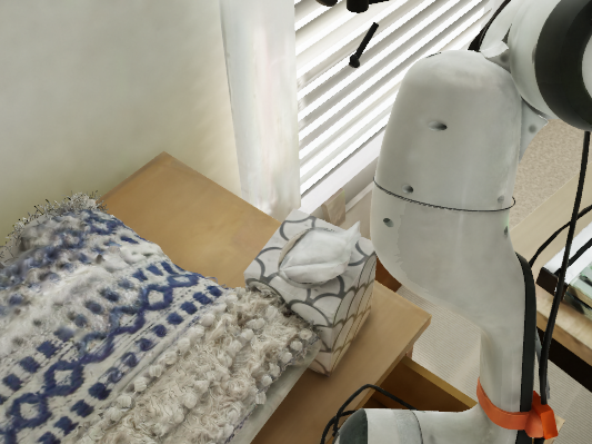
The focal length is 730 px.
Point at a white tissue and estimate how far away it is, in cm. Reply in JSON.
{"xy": [323, 249], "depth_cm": 78.8}
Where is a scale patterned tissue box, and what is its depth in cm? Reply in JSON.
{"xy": [342, 309], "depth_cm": 79.1}
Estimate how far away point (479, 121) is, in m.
0.521
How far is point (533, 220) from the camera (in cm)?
101.1
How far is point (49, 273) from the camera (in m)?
0.808
